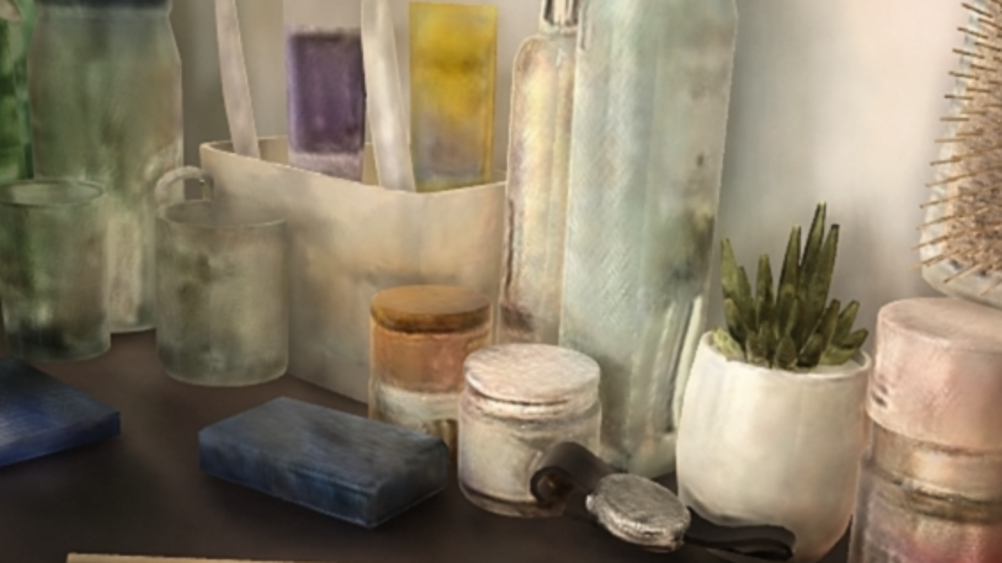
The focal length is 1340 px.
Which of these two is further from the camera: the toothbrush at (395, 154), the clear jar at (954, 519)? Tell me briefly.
Probably the toothbrush.
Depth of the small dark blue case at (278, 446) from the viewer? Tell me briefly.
The depth is 0.524 m.
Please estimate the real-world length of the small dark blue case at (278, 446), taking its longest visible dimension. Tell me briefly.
0.098 m, roughly.
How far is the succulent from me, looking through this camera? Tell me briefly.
I'd say 0.465 m.
